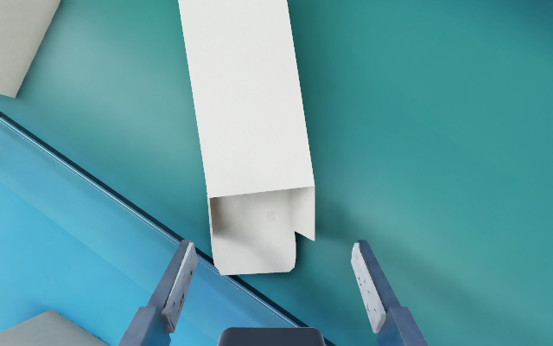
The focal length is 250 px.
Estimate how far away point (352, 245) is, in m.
0.18
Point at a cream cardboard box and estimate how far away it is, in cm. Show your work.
Pixel: (255, 177)
Endpoints: (199, 140), (305, 126)
Size in the image = sqrt((305 - 199)^2 + (140 - 126)^2) = 107 px
Actual size: about 6.6 cm
Depth = focal length * actual size / size in the image = 250 * 6.6 / 107 = 15.4 cm
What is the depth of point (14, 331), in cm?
18.3
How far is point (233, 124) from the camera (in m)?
0.15
